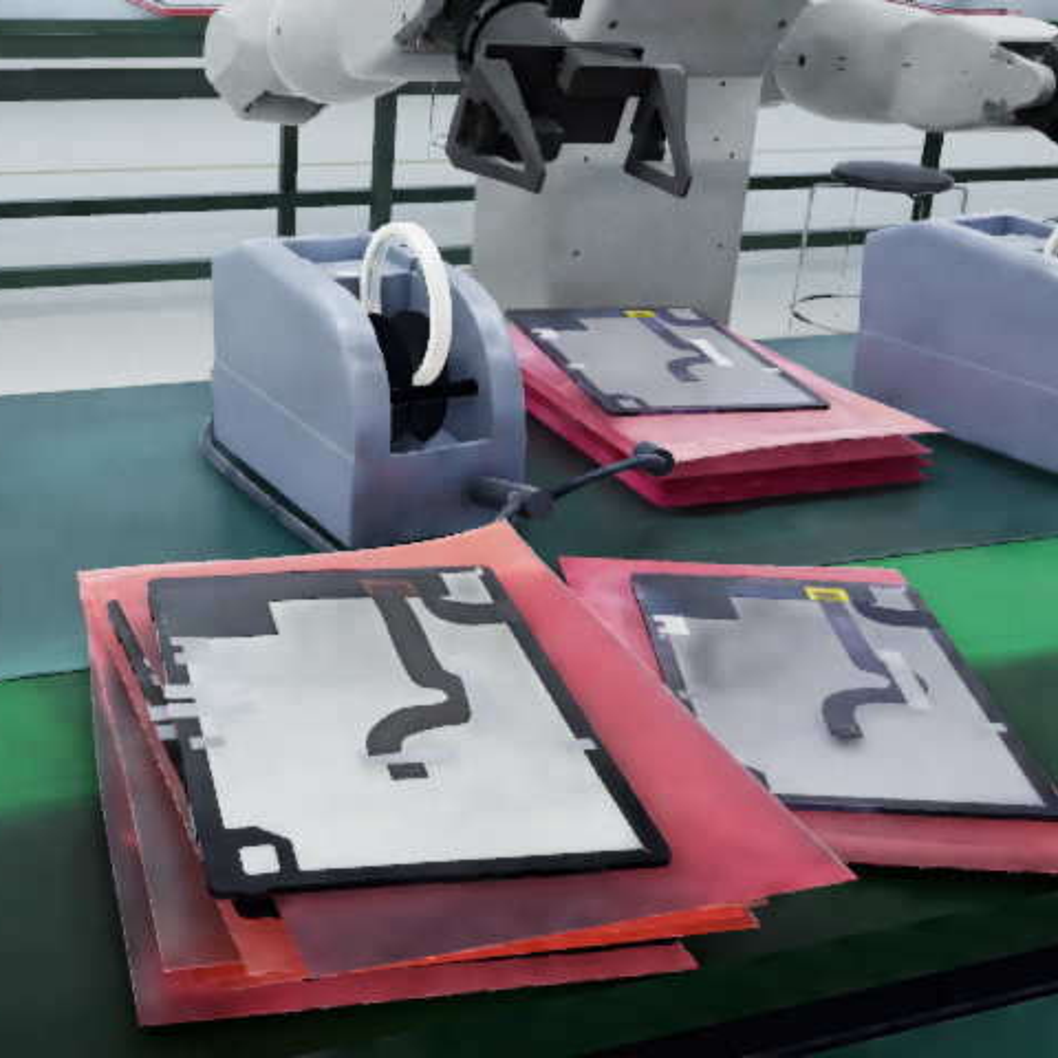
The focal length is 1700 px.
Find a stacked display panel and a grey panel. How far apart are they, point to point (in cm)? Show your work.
Stacked display panel: pixel (494, 779), depth ~ 59.2 cm
Grey panel: pixel (688, 380), depth ~ 112.6 cm
Gap across the image ~ 25.4 cm
Depth gap = 112.6 - 59.2 = 53.4 cm
Straight-line distance = sqrt(gap across the image**2 + depth gap**2) = sqrt(25.4**2 + 53.4**2) = 59.1 cm
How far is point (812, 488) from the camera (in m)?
1.049
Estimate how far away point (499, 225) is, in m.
1.461
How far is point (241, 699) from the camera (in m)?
0.636
